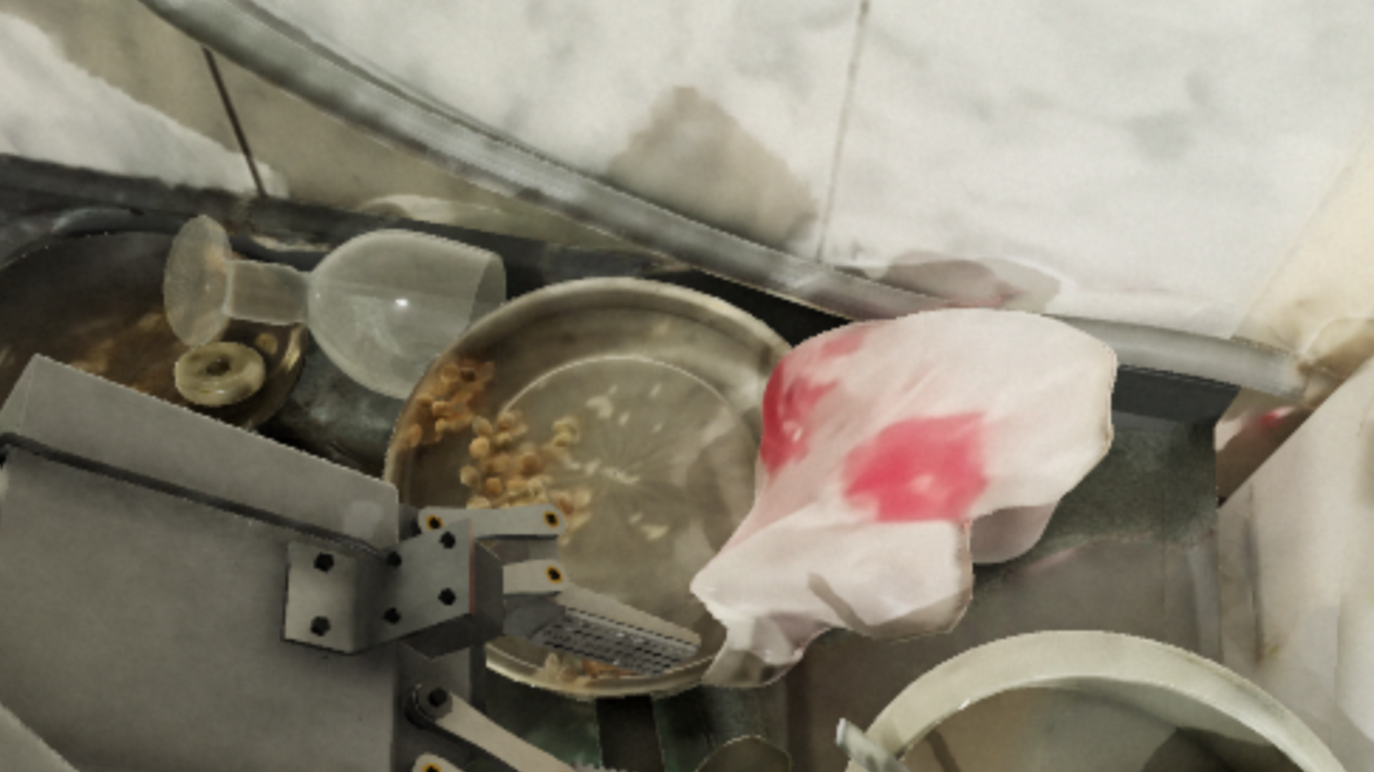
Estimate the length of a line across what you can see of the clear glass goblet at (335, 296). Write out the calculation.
Real span ≈ 16.2 cm
Edge pixels: (169, 255), (463, 328)
Span in the image = √((463 − 169)² + (328 − 255)²) = 303 px
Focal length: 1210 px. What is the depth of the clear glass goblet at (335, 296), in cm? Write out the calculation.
Depth = focal length × real span ÷ span in the image = 1210 × 16.2 ÷ 303 = 64.7 cm
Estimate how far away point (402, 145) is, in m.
0.595
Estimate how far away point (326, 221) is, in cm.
68.8
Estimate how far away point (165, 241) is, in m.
0.703
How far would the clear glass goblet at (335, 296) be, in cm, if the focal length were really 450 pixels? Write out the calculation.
Depth = focal length × real span ÷ span in the image = 450 × 16.2 ÷ 303 = 24.1 cm
